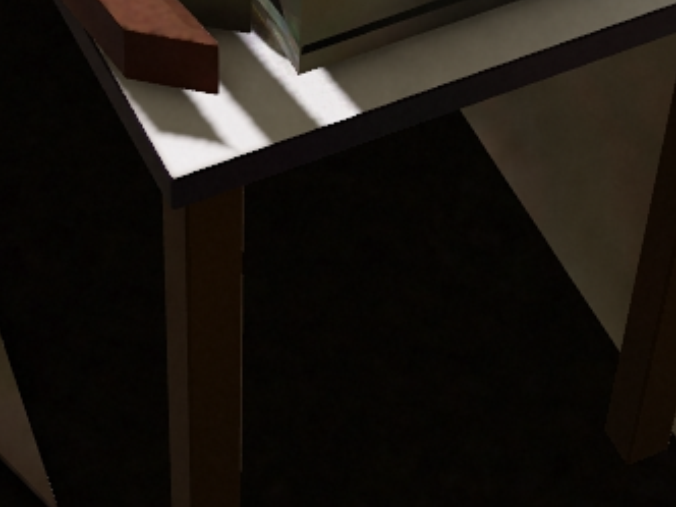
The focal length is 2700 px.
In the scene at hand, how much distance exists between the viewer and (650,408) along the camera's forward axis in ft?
8.744

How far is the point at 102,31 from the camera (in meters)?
2.052

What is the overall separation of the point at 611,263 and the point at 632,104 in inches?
9.23

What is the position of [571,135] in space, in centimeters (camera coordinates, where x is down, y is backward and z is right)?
(-12.0, -275.1, 23.7)

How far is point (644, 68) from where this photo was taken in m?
2.535

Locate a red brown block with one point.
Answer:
(155, 29)

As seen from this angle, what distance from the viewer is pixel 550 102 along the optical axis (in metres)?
2.772

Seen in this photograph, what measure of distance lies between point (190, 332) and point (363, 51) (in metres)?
0.287

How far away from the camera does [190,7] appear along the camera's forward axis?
6.803ft

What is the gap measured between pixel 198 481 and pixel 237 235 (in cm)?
33.8

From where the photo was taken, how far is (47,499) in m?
2.678

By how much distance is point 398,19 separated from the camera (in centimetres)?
205.6

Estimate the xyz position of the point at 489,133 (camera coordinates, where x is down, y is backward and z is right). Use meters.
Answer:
(-0.132, -2.960, 0.166)

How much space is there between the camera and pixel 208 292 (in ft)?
7.100
